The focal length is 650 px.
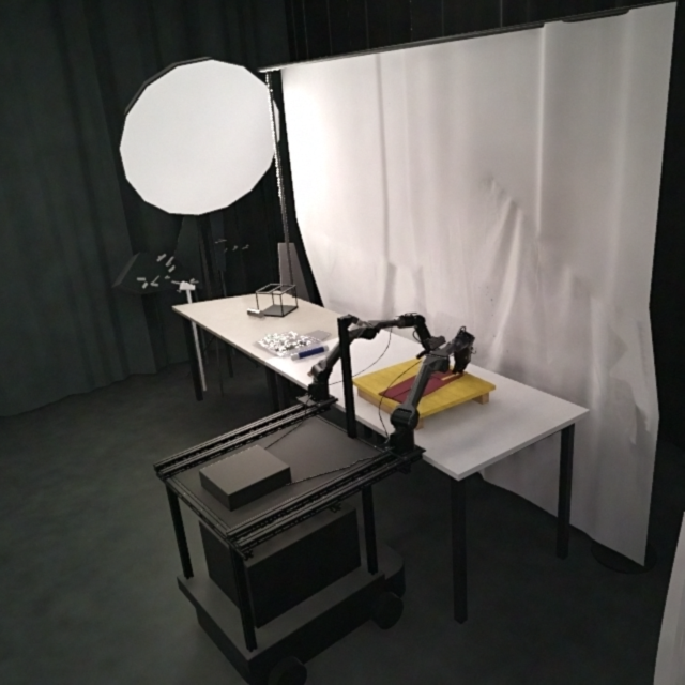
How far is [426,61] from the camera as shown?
3.107 metres

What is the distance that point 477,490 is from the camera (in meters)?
3.528

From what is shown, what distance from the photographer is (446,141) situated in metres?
3.142

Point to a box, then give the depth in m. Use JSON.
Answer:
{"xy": [259, 472], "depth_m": 2.365}

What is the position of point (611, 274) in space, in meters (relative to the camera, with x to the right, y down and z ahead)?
(1.061, -0.268, 2.565)

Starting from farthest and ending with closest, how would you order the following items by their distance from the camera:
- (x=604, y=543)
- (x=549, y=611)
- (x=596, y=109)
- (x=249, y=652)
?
(x=604, y=543), (x=549, y=611), (x=596, y=109), (x=249, y=652)

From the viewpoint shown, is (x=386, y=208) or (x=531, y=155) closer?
(x=531, y=155)

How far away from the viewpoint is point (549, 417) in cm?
267.8

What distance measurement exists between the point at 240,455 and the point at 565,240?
62.56 inches

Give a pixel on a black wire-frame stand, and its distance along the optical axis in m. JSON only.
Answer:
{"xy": [275, 313], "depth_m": 4.263}

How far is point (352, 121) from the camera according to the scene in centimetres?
372.2

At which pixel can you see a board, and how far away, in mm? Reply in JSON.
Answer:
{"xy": [482, 386], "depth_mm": 2814}

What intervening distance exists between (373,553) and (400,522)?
2.507 ft

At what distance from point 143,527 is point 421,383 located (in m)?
1.861

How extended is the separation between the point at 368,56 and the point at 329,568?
2.580m

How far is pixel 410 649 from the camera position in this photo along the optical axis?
8.419 feet

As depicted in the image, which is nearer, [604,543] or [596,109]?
[596,109]

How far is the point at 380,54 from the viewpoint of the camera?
3.387m

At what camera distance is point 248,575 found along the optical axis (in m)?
2.308

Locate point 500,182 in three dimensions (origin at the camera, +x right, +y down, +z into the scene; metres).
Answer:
(0.711, -0.721, 2.932)
